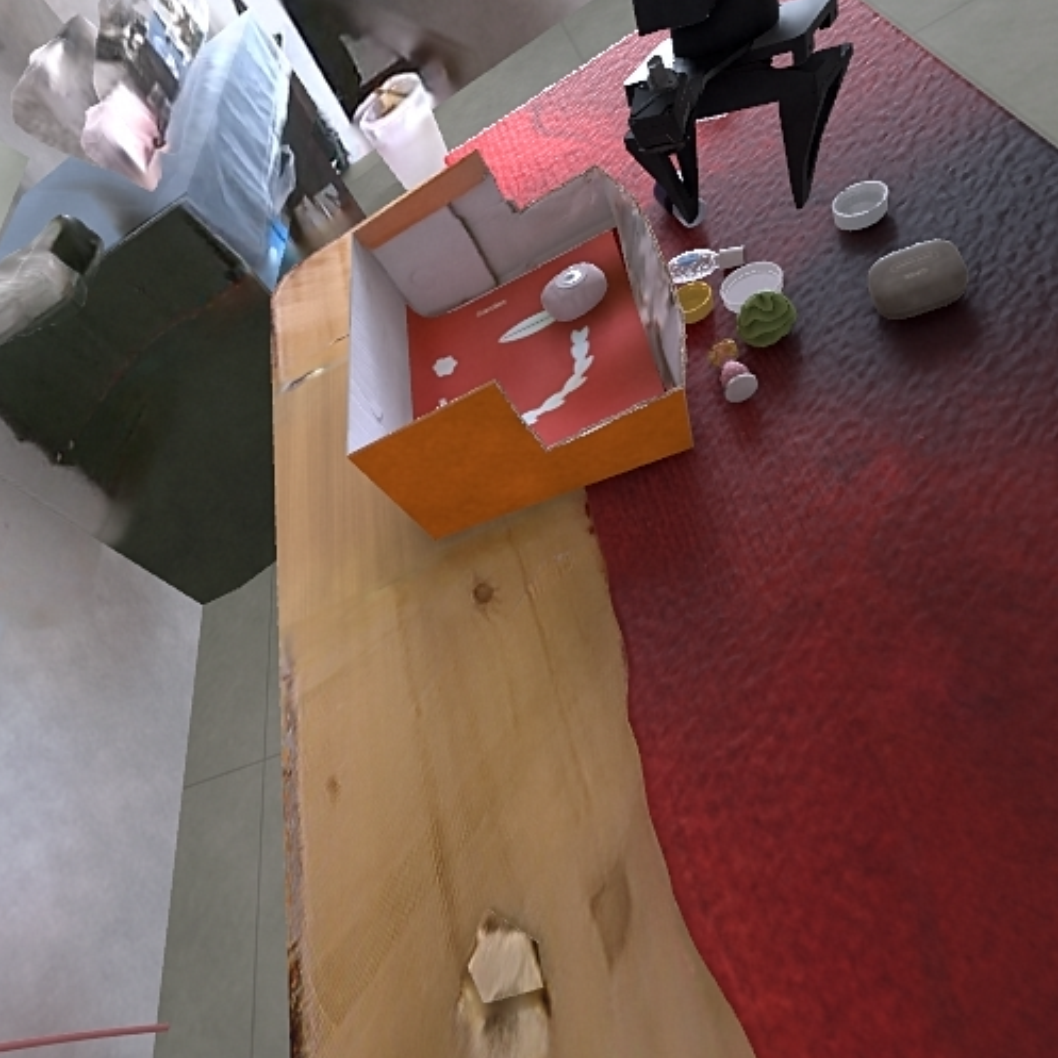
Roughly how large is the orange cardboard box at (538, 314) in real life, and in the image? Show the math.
Actual size ≈ 25.9 cm
Endpoints: (347, 383), (668, 268)
Apparent size = √((668 - 347)² + (383 - 268)²) = 341 px
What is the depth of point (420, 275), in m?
0.695
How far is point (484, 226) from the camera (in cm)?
65.7
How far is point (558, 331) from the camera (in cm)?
62.7
